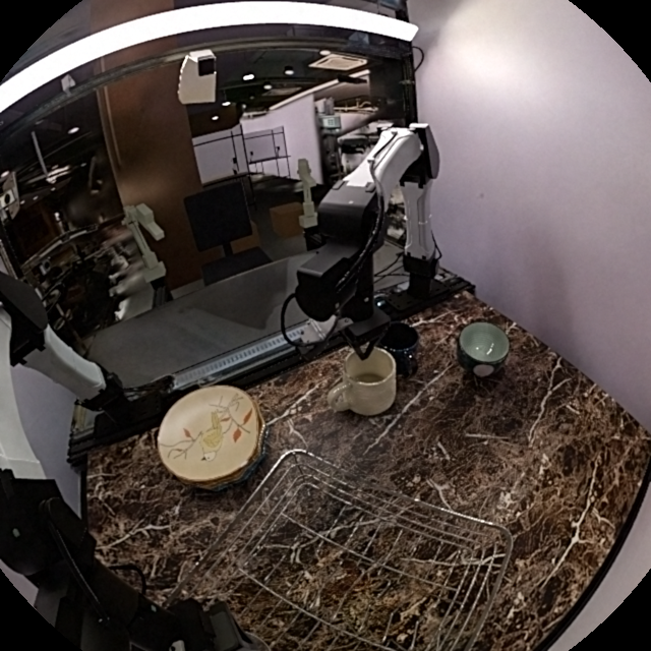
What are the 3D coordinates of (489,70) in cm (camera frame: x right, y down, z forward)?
(40.8, -63.3, 40.0)

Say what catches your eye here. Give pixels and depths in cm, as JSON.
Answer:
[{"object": "dark teal bowl", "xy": [466, 361], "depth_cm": 49.9}, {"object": "cream plate", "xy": [217, 432], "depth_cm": 43.4}, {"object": "metal wire dish rack", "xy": [484, 523], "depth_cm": 22.6}, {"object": "green container", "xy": [480, 336], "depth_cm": 55.0}, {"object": "cream mug", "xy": [359, 391], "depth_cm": 45.6}]

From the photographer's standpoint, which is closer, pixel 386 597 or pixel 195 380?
pixel 386 597

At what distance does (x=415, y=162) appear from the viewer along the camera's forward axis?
433 mm

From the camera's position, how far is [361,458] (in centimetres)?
42.7

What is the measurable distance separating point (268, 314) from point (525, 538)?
0.773m

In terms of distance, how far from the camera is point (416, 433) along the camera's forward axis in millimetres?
449

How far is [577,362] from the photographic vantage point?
52.2 cm

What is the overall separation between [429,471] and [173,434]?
1.457 ft

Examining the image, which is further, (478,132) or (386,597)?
(478,132)

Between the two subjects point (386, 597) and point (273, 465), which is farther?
point (273, 465)

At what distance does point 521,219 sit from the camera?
0.557 meters

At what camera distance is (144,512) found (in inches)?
13.69

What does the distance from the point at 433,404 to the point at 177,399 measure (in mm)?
544

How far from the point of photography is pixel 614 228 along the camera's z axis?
334 millimetres

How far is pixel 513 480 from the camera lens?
34.1 cm

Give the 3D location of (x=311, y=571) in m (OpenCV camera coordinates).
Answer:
(-0.019, 0.344, 0.285)

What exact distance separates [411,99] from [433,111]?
0.273ft
